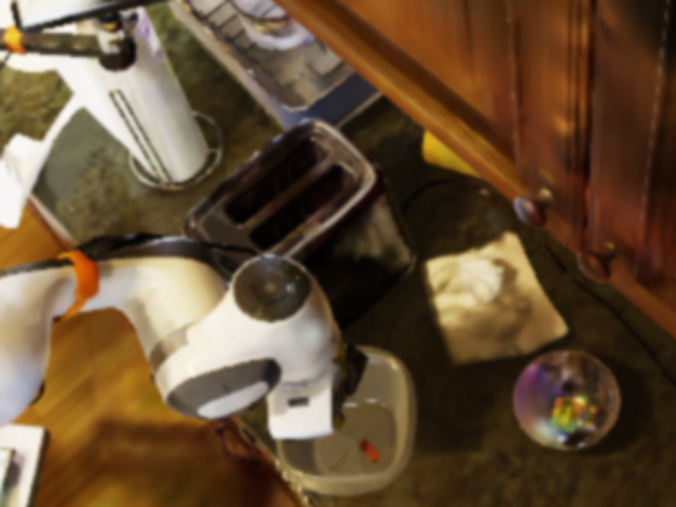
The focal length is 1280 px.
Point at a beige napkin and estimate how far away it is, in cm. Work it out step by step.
Position in the image: (464, 317)
Opposite edges: (434, 324), (539, 283)
Size in the image = √((539 - 434)² + (324 - 283)²) = 113 px
Physical size ≈ 13.9 cm
Depth = focal length × physical size / size in the image = 1280 × 13.9 / 113 = 157.5 cm
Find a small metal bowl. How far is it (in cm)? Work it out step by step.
Position in the image: (567, 376)
Opposite edges: (514, 401), (620, 401)
Size in the image = 620 - 514 = 106 px
Physical size ≈ 12.2 cm
Depth = focal length × physical size / size in the image = 1280 × 12.2 / 106 = 147.3 cm
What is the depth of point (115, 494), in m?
2.486
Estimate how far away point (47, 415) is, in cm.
257.5
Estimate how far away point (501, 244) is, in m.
1.614
